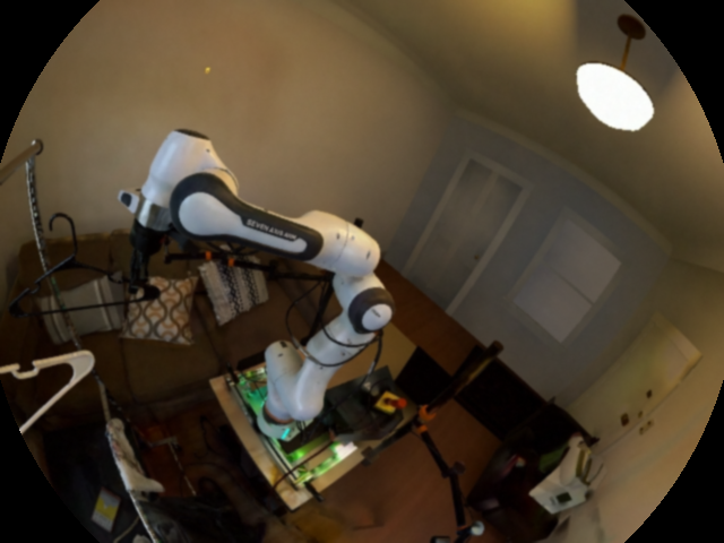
distance camera to the black coat hanger at (147,295): 442 mm
the surface at (115,315) depth value: 991 mm
measured depth of the emergency stop box at (389,404): 946 mm
lens-to-white coat hanger at (83,361) distance: 185 mm
the surface at (261,365) distance from lens: 1080 mm
the surface at (312,236) camera depth: 416 mm
farther-by the surface at (232,18) vs the surface at (207,182): 633 mm
more distant: the surface at (205,123) or the surface at (379,448): The surface at (205,123)
